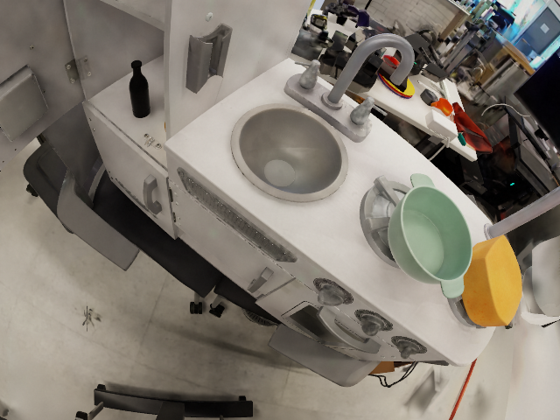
the light green pan at <433, 258> vs the black bottle at <137, 83> farther ... the black bottle
the oven knob at <327, 294> range from camera ... 34.8 cm
point <191, 276> depth estimate ... 67.4 cm
nearer to lens (the cabinet door at <153, 185> / the yellow sponge at <490, 276>) ... the yellow sponge
the tap spout at <367, 46> camera distance ... 31.7 cm
camera-to-point <353, 83> distance ... 88.5 cm
camera depth of point <271, 57> ... 41.5 cm
